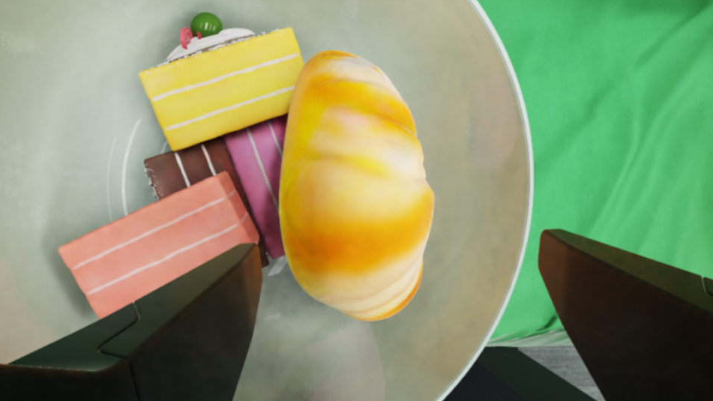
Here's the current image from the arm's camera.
Query: Quick check: fingertips to the yellow cake at (225, 63), along the approach axis, how far? I need it in centimeters. Digits only.
Result: 9.2
Query: In the wrist cam view, is the yellow cake at (225, 63) up or down from where the gripper points, and by how much? I need it in centimeters.
Result: up: 3.7
Query: Give the end-effector-frame move to the yellow orange bread at (374, 261), all three parts. I need it in centimeters.
Result: left: 0.5, down: 1.7, forward: 2.8
Query: How much does the wrist need to advance for the fingertips to be even with point (214, 94)? I need it in centimeters. Digits only.
Result: 8.9
